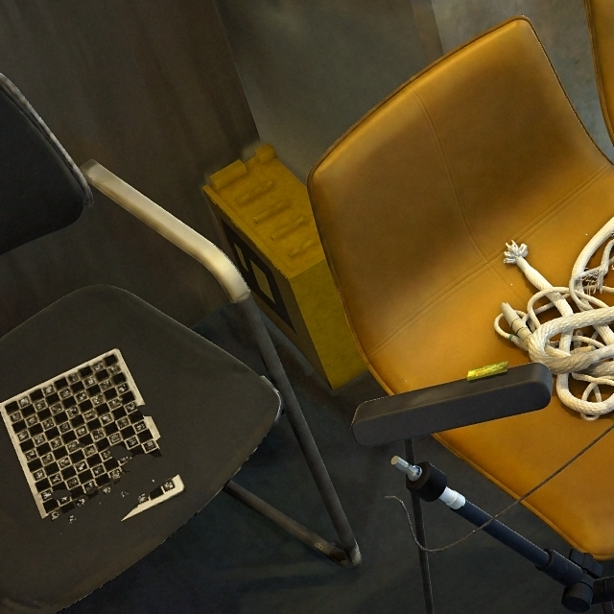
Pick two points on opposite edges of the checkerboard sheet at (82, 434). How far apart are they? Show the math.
True size ≈ 18.1 cm
Opposite edges: (21, 464), (137, 409)
Apparent size = sqrt((137 - 21)^2 + (464 - 409)^2) = 128 px
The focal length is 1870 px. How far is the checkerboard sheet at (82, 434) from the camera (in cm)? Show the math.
Depth = focal length * true size / apparent size = 1870 * 18.1 / 128 = 264.4 cm
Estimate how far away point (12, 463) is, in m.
2.654
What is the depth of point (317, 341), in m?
3.120
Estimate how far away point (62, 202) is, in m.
2.724
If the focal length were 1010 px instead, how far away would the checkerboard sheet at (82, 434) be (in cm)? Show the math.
Depth = focal length * true size / apparent size = 1010 * 18.1 / 128 = 142.8 cm
